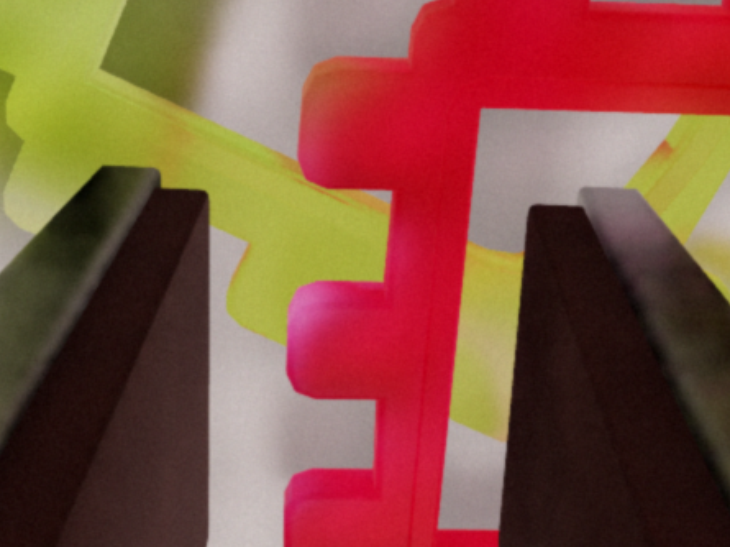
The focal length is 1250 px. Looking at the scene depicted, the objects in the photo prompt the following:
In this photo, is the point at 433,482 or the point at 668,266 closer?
the point at 668,266

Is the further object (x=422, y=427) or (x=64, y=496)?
(x=422, y=427)

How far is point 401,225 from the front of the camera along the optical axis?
7.3 cm

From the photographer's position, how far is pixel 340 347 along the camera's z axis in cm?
7.7

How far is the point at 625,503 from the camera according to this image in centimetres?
4.3

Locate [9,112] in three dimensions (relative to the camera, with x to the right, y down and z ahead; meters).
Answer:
(-0.022, -0.010, 0.077)

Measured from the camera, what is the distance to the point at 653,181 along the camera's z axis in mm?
78

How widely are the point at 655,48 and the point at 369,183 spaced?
0.018 m

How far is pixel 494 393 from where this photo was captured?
0.273 ft

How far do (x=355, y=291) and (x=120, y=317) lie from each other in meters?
0.025

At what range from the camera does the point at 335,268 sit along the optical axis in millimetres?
80

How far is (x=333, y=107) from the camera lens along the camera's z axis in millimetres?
70

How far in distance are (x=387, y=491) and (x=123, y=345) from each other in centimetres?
3.5

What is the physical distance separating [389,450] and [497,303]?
0.038 ft

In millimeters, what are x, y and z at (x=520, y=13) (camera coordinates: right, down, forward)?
(9, -14, 68)

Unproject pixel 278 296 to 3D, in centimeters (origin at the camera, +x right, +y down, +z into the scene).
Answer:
(-0.6, 0.1, 8.1)

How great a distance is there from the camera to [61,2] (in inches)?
2.92

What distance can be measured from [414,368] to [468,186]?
13mm

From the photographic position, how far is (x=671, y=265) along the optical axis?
2.36 inches

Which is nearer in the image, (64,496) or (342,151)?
(64,496)
